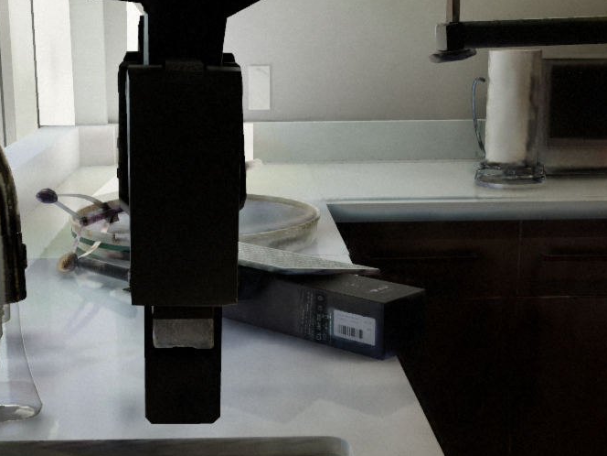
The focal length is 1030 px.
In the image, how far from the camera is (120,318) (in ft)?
4.302

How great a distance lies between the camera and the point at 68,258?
1.541 meters

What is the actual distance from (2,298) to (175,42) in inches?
14.48

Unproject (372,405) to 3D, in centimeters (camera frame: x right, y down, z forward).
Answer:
(6.8, 17.5, 101.7)

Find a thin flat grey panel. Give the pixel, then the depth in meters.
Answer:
[282, 260], 1.271 meters

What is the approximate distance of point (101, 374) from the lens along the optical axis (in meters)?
1.099

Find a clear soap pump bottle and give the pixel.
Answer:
(1, 345)

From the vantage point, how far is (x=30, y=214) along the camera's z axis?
6.623 feet

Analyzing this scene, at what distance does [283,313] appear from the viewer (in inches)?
48.71

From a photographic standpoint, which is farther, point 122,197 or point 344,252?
point 344,252

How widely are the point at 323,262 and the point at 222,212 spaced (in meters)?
1.078

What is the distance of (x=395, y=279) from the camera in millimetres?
2199

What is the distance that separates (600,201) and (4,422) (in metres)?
1.525

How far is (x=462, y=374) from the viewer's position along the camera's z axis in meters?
2.250

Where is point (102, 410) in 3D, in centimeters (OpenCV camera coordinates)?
(-19.7, 17.9, 99.7)

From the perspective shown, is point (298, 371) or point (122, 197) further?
point (298, 371)

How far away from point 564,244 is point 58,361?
135.4cm

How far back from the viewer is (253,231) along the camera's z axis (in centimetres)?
169.7

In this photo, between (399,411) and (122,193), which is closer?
(122,193)
